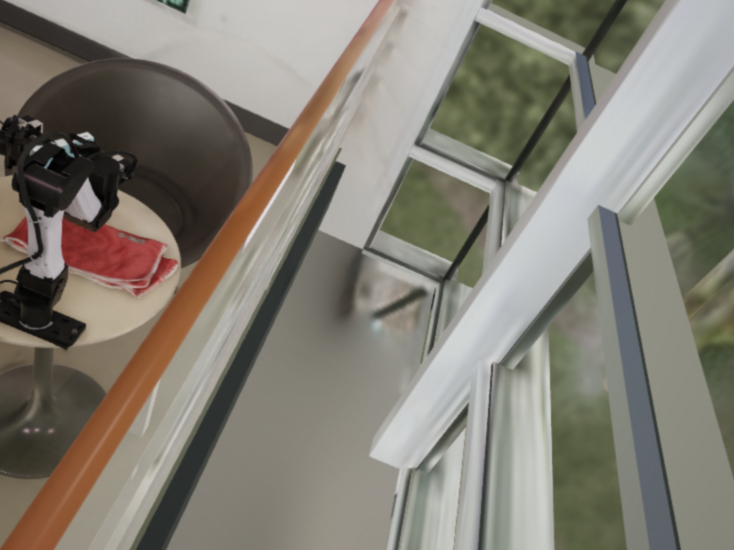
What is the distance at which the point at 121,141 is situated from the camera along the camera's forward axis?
2.372 meters

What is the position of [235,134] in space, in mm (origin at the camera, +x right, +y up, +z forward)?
(-474, 504, 2335)

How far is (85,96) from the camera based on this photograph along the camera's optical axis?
2268 millimetres

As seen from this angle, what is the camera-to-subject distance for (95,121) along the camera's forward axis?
7.588 ft

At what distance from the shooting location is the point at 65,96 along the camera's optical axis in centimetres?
222.9

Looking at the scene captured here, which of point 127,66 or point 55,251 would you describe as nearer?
point 55,251

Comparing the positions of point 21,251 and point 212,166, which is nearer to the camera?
point 21,251

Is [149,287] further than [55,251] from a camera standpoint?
Yes

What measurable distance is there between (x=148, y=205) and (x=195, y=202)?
0.537 ft

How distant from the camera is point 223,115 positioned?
7.672 ft

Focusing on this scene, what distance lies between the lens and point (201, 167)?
7.833ft

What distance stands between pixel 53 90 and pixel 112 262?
35.93 inches

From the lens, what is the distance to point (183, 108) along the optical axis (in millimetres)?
2364

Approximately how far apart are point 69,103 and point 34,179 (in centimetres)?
121.6

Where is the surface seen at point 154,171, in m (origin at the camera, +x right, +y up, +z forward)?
(-0.791, 0.385, 2.417)

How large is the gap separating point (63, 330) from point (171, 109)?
3.864 feet

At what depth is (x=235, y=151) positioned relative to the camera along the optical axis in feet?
7.661

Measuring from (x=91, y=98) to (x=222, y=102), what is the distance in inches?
17.64

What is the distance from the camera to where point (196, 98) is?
2.345m

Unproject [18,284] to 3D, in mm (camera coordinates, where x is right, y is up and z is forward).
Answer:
(-736, -20, 1374)

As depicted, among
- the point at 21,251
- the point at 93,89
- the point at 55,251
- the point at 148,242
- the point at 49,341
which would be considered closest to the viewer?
the point at 55,251

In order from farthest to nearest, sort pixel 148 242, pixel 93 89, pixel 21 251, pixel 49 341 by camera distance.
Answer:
pixel 93 89, pixel 148 242, pixel 21 251, pixel 49 341

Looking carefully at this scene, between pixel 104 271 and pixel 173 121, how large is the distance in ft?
3.111
